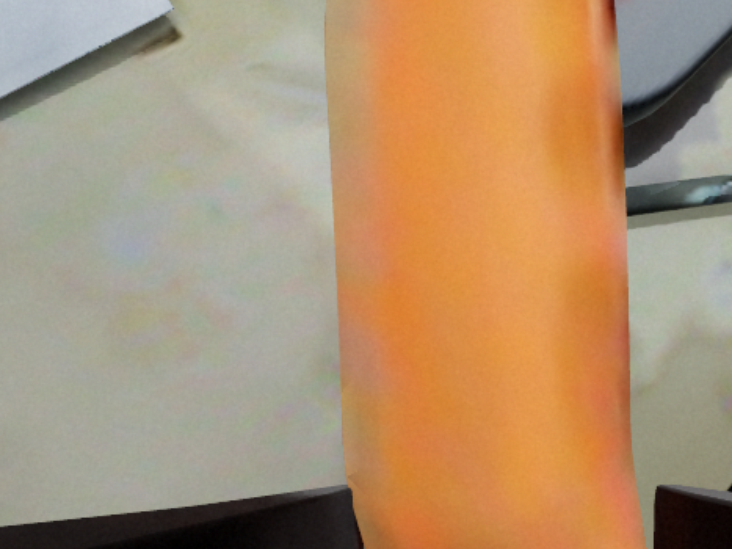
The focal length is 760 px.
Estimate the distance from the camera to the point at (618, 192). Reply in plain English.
From where the picture was taken, the point at (618, 192) is about 7.8 cm away.

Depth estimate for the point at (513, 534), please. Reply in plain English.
From the lens, the point at (513, 534) is about 8.1 cm away.

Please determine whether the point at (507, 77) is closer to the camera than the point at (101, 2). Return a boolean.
True

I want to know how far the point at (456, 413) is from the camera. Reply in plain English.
From the lens, the point at (456, 413) is about 7.9 cm away.

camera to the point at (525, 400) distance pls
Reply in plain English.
The distance between the lens and the point at (525, 400) is 7.9 cm.

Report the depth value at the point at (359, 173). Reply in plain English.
In camera coordinates, the point at (359, 173) has a depth of 7.7 cm.

